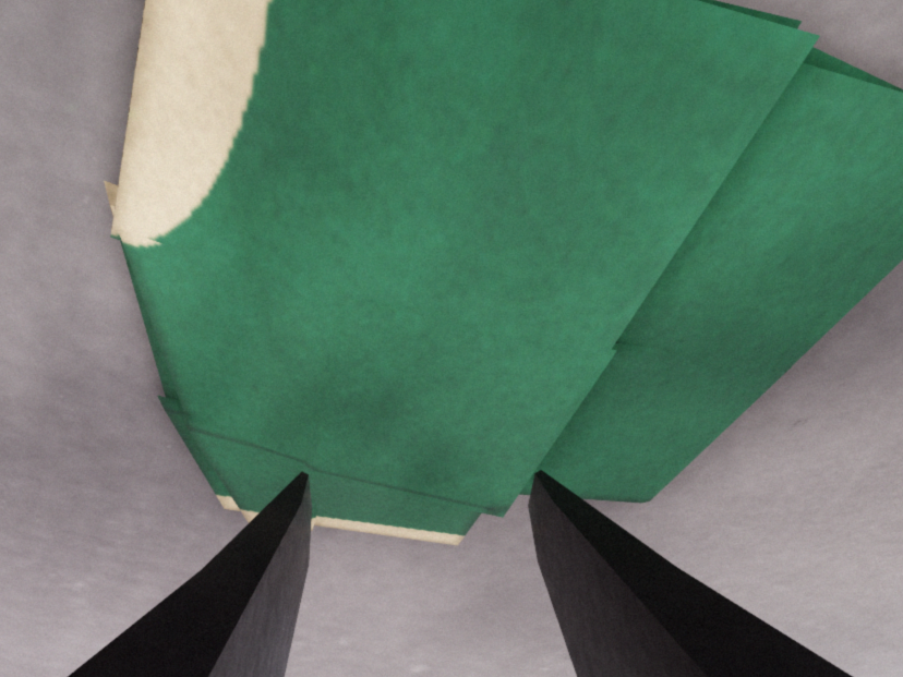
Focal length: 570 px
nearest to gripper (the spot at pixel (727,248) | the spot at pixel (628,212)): the spot at pixel (628,212)
